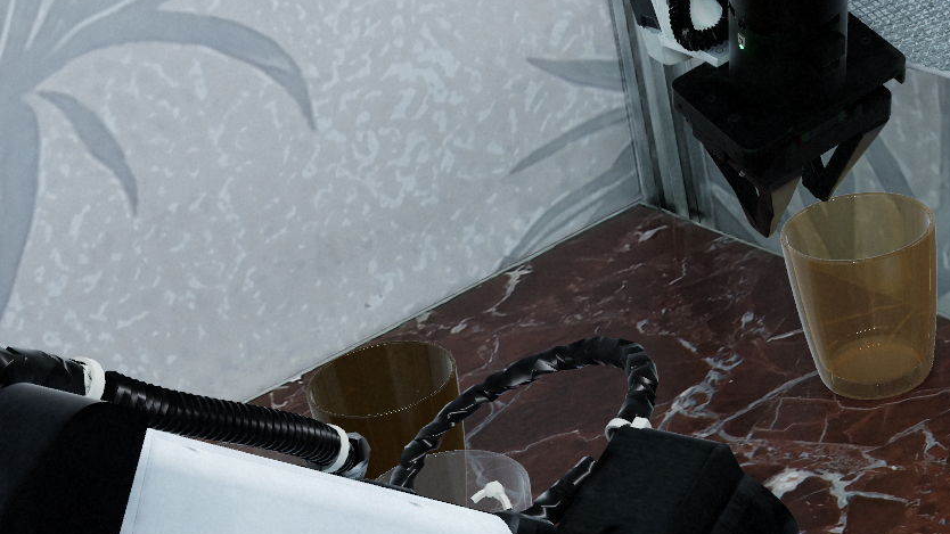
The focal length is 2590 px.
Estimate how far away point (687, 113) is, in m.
1.283
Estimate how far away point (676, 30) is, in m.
1.297
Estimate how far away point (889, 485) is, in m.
1.330
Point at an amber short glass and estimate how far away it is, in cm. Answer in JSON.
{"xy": [852, 280], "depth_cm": 136.4}
